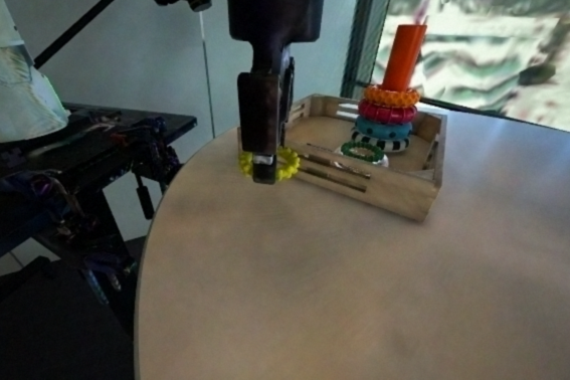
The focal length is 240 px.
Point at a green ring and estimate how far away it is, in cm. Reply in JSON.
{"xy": [343, 150], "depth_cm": 36.8}
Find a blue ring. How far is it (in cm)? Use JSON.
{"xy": [361, 125], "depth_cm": 42.3}
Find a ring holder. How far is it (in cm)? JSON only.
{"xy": [395, 70], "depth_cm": 37.6}
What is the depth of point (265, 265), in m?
0.23
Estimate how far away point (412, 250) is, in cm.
24.4
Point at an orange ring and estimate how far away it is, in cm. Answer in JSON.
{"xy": [396, 101], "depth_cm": 37.4}
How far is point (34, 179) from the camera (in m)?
0.28
